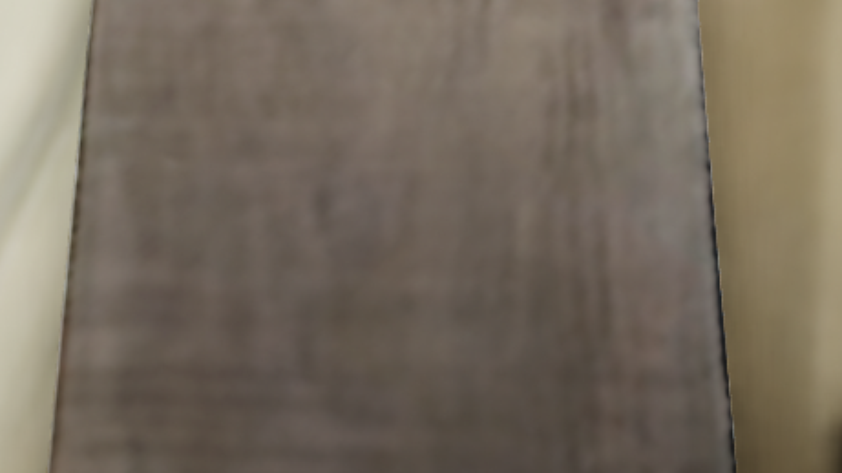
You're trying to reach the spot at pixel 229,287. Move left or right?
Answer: Left.
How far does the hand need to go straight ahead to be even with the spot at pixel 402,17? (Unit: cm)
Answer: 1.8 cm.
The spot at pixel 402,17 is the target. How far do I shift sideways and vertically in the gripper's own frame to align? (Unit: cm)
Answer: Right 0.2 cm, then up 4.5 cm.
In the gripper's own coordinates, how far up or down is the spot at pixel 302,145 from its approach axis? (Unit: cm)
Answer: Up 3.1 cm.
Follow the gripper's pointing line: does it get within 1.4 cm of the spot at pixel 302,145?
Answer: No.
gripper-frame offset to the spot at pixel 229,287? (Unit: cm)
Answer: Left 1.6 cm, then up 1.7 cm, then forward 0.6 cm.
